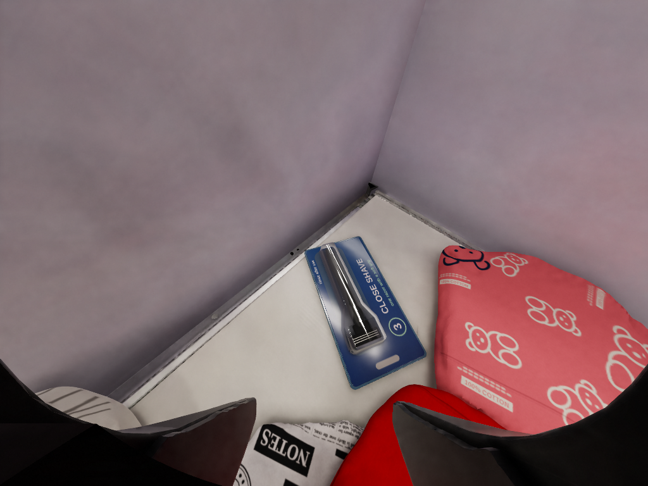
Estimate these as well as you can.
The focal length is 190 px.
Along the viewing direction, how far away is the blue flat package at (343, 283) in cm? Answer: Approx. 26.8 centimetres
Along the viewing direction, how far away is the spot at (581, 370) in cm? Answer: Approx. 20.7 centimetres
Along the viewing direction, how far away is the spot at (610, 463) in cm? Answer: Approx. 2.8 centimetres
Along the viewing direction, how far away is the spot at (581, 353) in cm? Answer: Approx. 21.7 centimetres
